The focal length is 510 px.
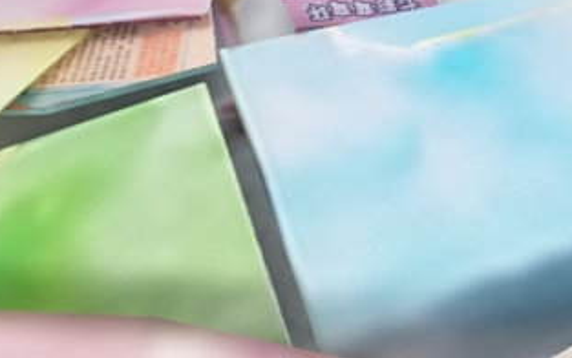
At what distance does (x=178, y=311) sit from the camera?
183 mm

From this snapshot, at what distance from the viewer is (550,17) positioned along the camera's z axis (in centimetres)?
20.9

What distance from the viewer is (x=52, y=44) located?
24.4 cm

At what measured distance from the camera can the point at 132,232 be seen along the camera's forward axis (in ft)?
0.657

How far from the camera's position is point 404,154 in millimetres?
188

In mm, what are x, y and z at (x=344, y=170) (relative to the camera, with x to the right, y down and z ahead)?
(24, -3, 190)

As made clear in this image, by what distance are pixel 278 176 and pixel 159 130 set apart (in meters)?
0.056

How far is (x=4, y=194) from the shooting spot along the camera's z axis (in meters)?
0.219

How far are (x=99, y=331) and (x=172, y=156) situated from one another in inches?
3.15

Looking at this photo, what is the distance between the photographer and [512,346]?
149 mm

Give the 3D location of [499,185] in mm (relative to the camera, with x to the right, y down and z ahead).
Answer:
(79, 2, 175)

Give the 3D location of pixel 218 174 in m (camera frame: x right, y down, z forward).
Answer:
(-0.022, -0.003, 0.204)

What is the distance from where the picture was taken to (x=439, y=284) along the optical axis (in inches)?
6.41

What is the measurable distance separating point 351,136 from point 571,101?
90mm

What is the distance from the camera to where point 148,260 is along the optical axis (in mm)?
194

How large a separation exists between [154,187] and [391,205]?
8.9cm
